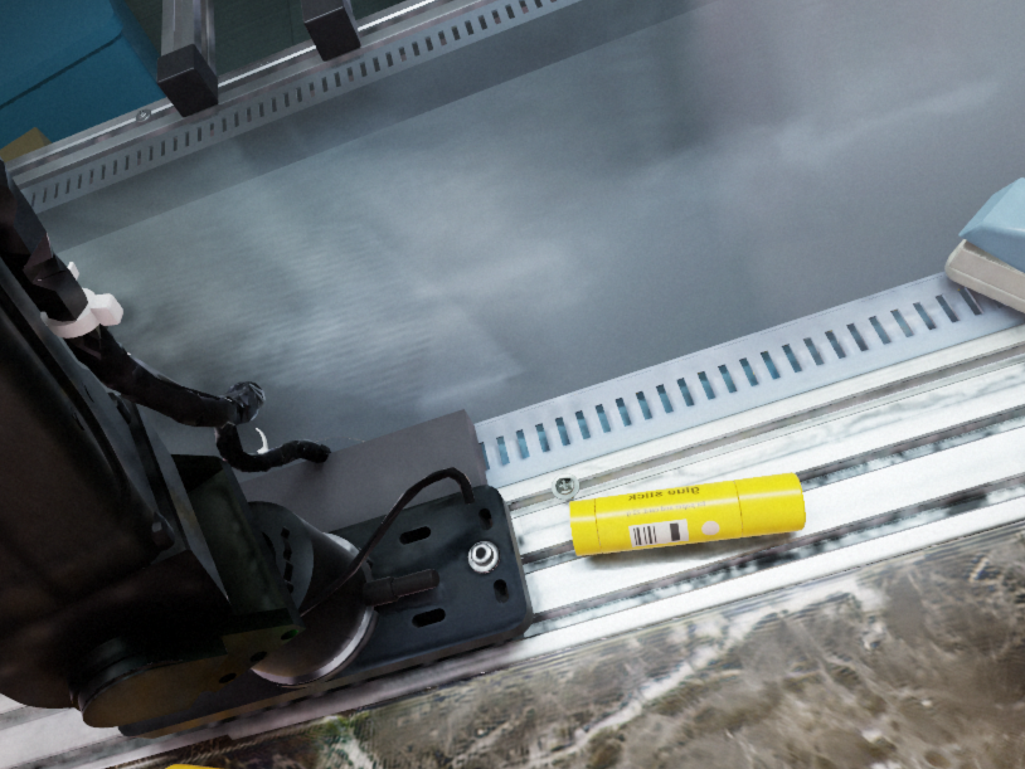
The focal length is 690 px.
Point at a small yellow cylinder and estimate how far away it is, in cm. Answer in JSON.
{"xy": [639, 519], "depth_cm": 30.4}
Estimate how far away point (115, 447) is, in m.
0.180
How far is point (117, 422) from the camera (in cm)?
20.3
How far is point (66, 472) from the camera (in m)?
0.162
